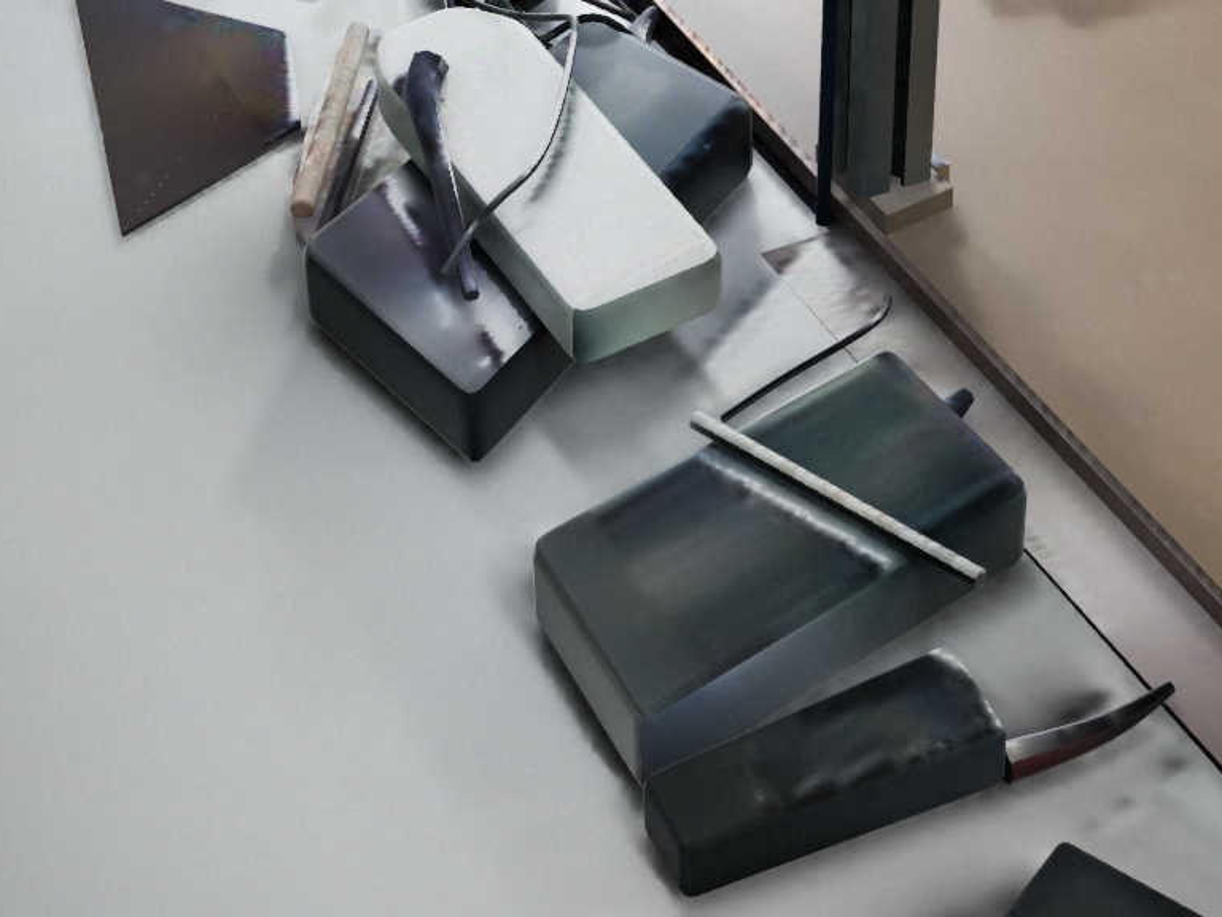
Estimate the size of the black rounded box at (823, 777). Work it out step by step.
Real size ≈ 15.0 cm
Edge pixels: (657, 849), (990, 706)
Apparent size = √((990 − 657)² + (849 − 706)²) = 362 px
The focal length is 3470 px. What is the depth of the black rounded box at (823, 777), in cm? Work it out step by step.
Depth = focal length × real size ÷ apparent size = 3470 × 15.0 ÷ 362 = 143.8 cm
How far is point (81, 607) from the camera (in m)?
1.501
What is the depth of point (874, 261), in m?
1.698
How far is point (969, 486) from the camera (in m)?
1.497
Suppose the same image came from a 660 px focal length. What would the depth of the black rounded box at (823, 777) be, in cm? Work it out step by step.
Depth = focal length × real size ÷ apparent size = 660 × 15.0 ÷ 362 = 27.3 cm
